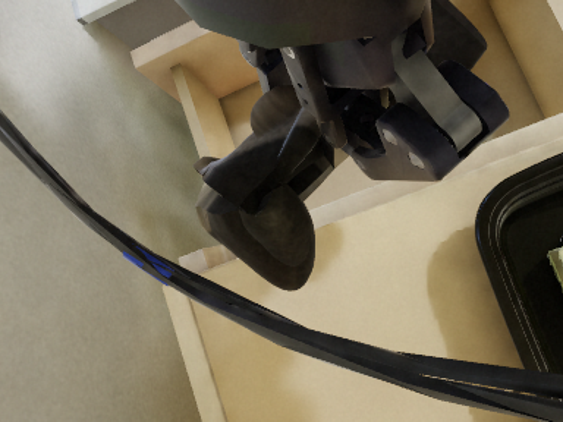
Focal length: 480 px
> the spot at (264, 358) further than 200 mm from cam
yep
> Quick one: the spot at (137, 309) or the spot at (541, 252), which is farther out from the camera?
the spot at (137, 309)
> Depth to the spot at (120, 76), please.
roughly 626 mm
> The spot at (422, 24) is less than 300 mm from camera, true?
yep
